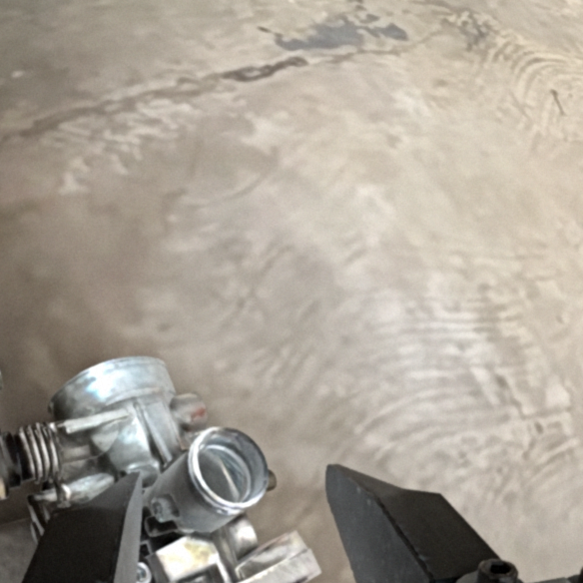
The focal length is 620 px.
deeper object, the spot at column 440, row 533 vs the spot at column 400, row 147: the spot at column 400, row 147
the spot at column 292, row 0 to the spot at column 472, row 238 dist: 189 mm
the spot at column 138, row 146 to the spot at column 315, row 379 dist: 132 mm
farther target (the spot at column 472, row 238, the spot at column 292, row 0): the spot at column 292, row 0
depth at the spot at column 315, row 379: 242 mm
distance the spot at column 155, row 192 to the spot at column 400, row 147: 135 mm
